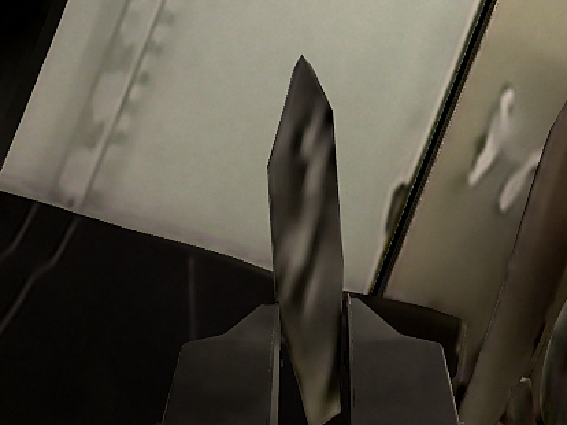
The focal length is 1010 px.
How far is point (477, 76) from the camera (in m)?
0.320
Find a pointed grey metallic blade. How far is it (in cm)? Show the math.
Position in the image: (317, 244)
Endpoints: (271, 244), (342, 240)
Span in pixels = sqrt((342 - 271)^2 + (244 - 240)^2) = 71 px
Real span: about 1.2 cm
Distance from the camera = focal length * real span / span in pixels = 1010 * 1.2 / 71 = 17.1 cm
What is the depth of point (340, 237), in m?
0.165
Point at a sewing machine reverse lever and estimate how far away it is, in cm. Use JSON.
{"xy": [485, 401], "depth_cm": 23.8}
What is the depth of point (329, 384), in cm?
16.6
